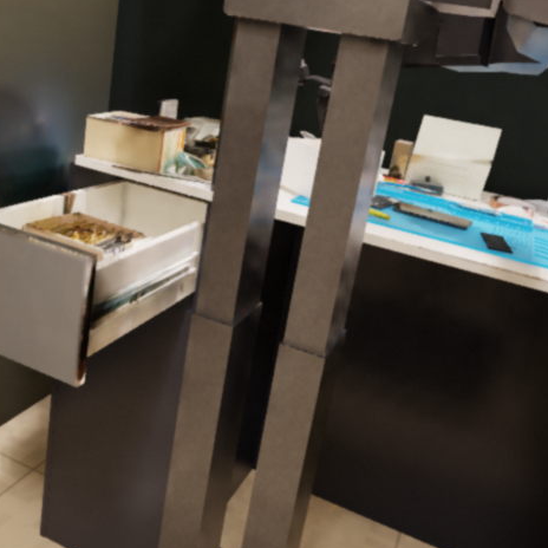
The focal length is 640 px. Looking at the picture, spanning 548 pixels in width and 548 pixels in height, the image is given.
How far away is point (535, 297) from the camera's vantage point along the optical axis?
4.840 ft

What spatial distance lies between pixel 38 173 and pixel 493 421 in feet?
4.305

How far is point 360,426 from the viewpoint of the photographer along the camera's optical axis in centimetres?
173.0

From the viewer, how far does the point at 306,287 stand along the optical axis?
589 mm

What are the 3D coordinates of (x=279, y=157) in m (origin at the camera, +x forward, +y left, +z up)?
(0.620, -0.005, 0.114)

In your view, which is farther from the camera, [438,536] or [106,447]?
[438,536]

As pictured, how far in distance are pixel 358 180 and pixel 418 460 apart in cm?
130.8

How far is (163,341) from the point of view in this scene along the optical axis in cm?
125.8

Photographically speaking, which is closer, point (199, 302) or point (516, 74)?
point (199, 302)

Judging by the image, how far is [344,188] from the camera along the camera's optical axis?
550 millimetres

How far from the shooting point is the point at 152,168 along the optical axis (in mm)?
1175

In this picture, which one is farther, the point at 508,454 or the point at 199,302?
the point at 508,454

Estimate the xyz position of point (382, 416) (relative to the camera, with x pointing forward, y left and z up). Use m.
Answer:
(1.699, -0.276, -0.361)

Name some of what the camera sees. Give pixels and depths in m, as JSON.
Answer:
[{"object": "open drawer", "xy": [43, 331], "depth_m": 0.903}]

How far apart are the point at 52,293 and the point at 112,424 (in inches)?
22.22

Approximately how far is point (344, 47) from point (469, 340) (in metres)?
1.169

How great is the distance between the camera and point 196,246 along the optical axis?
116.4cm

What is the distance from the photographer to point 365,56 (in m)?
0.513
